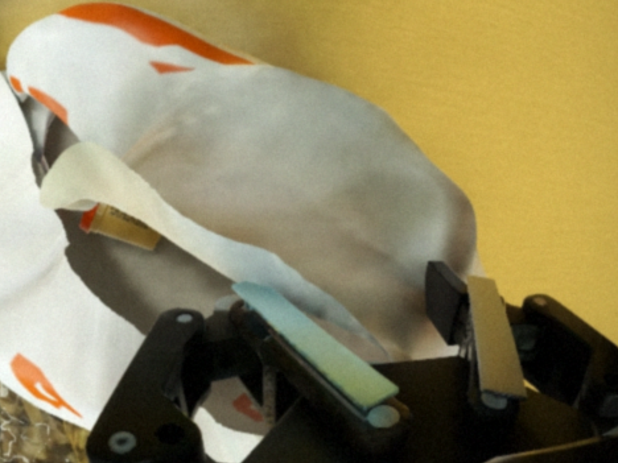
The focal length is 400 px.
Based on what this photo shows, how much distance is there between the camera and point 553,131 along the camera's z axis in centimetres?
33.5

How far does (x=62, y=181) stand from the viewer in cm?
13.1

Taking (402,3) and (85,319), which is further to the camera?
(402,3)

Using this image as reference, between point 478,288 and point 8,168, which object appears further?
point 8,168

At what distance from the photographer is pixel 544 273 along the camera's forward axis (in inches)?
14.28

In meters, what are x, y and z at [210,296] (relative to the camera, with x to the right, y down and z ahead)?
(-0.076, 0.050, 0.301)

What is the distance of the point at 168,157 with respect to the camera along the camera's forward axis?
0.172m

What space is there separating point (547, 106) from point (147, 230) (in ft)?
1.202

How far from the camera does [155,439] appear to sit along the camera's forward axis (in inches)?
2.55

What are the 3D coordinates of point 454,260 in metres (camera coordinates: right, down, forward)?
(0.061, 0.012, 0.159)

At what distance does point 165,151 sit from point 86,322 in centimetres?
8.9

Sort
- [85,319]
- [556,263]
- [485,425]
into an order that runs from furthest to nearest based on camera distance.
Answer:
[556,263] > [85,319] > [485,425]

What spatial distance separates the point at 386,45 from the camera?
0.960 feet

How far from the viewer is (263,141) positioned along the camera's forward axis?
0.169m

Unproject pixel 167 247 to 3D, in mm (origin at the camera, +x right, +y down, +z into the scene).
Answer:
(-106, 12, 288)

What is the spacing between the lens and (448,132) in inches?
12.41

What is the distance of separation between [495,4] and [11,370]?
445mm

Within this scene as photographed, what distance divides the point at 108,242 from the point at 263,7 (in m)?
0.213

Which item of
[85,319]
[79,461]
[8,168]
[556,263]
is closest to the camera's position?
[85,319]

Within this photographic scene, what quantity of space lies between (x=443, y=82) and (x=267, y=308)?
0.280m

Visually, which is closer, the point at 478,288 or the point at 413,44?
the point at 478,288

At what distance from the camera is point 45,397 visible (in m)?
0.158

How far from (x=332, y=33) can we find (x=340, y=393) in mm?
278
